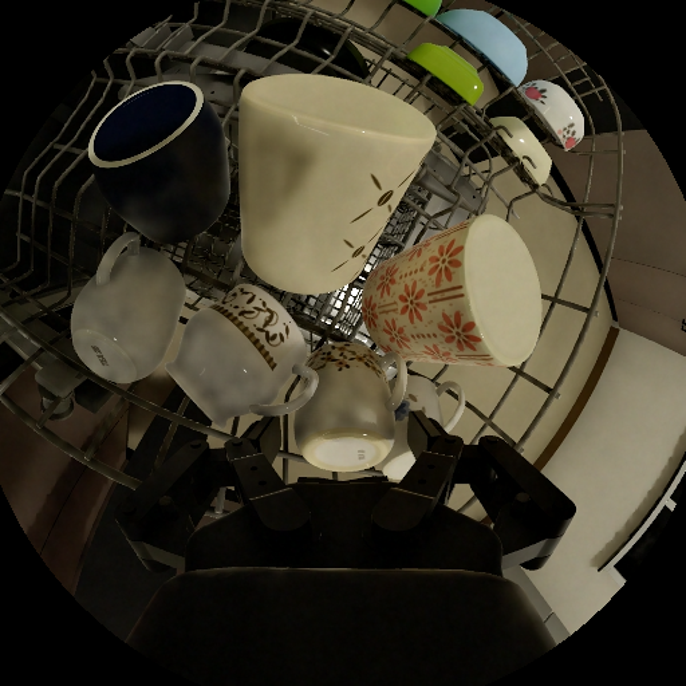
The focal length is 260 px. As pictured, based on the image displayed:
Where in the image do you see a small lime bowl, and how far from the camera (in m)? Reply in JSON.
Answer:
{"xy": [453, 75], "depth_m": 0.102}

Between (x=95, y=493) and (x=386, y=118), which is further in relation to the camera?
(x=95, y=493)

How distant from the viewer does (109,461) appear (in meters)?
0.467

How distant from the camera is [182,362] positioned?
108 mm

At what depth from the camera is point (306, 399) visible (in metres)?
0.130

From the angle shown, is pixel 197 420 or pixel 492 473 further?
pixel 197 420

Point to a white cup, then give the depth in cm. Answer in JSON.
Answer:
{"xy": [351, 428], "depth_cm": 12.3}

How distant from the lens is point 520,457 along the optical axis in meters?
0.074

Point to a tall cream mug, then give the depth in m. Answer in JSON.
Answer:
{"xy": [332, 150], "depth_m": 0.059}

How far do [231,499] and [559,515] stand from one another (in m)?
1.070

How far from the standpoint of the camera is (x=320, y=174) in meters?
0.068

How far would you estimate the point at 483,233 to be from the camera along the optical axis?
0.327 ft

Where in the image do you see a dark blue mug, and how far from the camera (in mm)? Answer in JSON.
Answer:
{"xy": [188, 174], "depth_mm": 78}

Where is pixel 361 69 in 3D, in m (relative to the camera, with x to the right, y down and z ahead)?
(0.024, -0.360, 0.195)

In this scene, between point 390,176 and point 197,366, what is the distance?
113 mm

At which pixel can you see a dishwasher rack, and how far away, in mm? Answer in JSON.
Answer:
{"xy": [59, 347], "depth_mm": 92}

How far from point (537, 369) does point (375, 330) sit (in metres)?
1.318

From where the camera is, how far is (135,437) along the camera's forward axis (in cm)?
68.2

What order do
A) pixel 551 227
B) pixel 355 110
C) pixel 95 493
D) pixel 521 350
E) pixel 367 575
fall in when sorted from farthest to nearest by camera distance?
pixel 551 227, pixel 95 493, pixel 521 350, pixel 355 110, pixel 367 575

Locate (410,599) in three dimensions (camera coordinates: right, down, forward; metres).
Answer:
(0.007, 0.026, 0.016)

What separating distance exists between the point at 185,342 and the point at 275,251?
6.3 centimetres

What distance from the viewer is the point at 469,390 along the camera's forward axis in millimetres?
943
